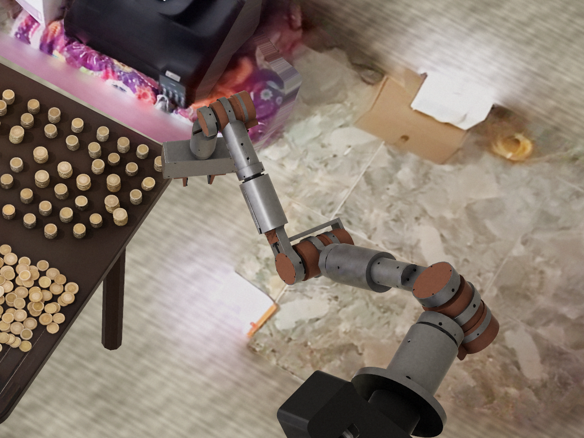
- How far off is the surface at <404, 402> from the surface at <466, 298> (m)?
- Approximately 0.23 meters
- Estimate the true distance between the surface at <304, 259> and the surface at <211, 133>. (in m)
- Approximately 0.29 meters
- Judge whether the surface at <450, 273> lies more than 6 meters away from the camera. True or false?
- False
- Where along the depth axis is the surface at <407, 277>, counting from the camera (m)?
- Approximately 3.94 meters
